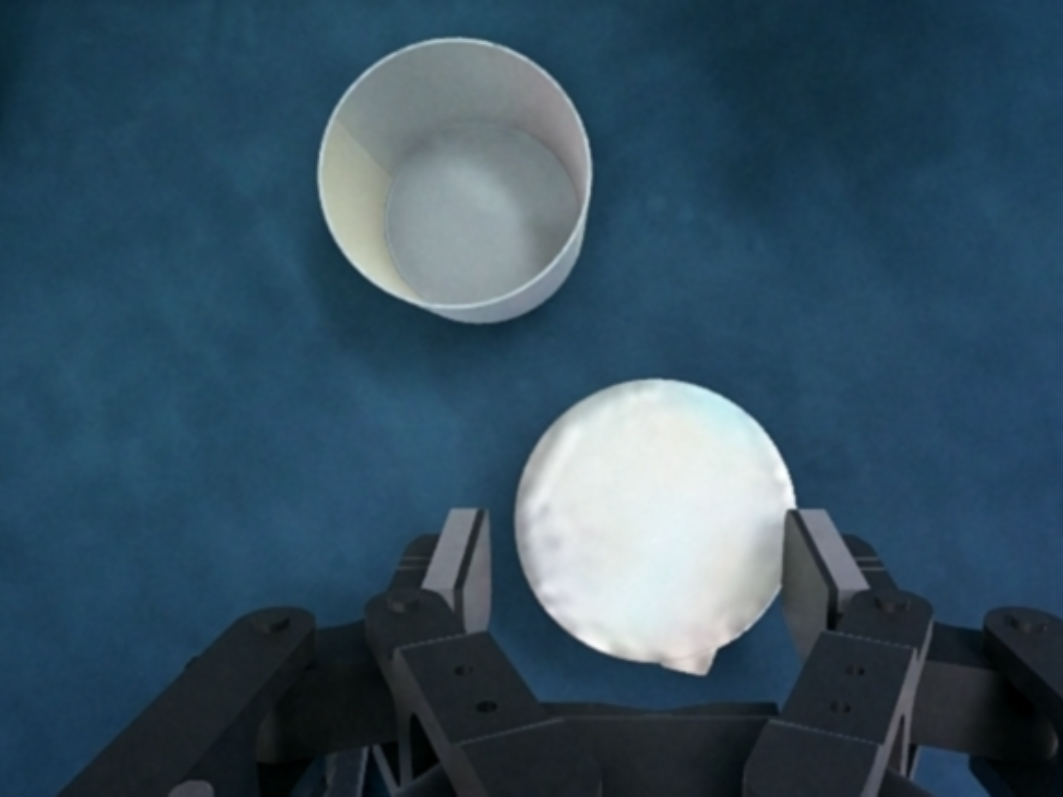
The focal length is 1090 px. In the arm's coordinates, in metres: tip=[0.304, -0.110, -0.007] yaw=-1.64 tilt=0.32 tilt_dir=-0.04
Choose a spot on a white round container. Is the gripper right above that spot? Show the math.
White round container: at (460, 142)
Going straight down, the gripper lands at: (636, 558)
Error right in the picture ~ -0.041 m
Error up in the picture ~ 0.093 m
Picture right, in the arm's axes = (cos(yaw), sin(yaw)) = (cos(-1.64), sin(-1.64)) = (-0.069, -0.998)
Picture up, in the arm's axes = (-sin(yaw), cos(yaw)) = (0.998, -0.069)
Move = error right * picture right + error up * picture up = -0.041 * (-0.069, -0.998) + 0.093 * (0.998, -0.069) = (0.096, 0.035) m
Target = tip + move = (0.304, -0.110) + (0.096, 0.035) = (0.400, -0.075) m
Length of the move = sqrt(0.096**2 + 0.035**2) = 0.102 m
Lined up (within 0.02 m)? 0.102 >= 0.02, so no
